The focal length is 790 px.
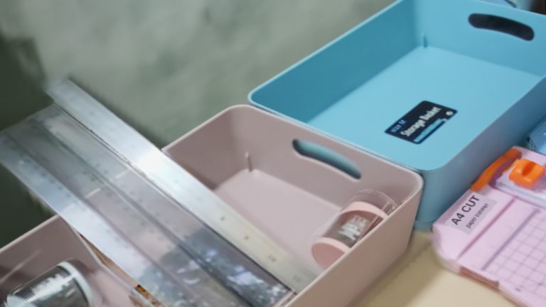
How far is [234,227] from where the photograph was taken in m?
0.650

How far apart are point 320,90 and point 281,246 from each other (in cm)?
24.1

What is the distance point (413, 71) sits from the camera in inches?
34.79

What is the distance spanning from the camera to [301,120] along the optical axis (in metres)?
0.821

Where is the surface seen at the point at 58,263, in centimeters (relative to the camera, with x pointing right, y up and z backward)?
(-17.4, -8.9, -64.3)

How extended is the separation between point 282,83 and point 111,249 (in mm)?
264

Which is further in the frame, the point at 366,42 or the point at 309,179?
the point at 366,42

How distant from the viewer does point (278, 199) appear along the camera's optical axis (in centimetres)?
72.5

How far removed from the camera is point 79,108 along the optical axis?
0.725 m

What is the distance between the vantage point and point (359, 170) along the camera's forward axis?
26.44 inches

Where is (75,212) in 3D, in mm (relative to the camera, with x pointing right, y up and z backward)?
(-162, -48, -645)

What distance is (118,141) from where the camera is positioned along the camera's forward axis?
0.702 m

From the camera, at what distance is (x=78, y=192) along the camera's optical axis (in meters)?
0.659

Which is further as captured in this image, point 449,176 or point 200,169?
point 200,169

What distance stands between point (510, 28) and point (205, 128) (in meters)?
0.357

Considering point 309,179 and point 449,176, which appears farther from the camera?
point 309,179

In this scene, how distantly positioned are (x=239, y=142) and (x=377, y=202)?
17.5cm

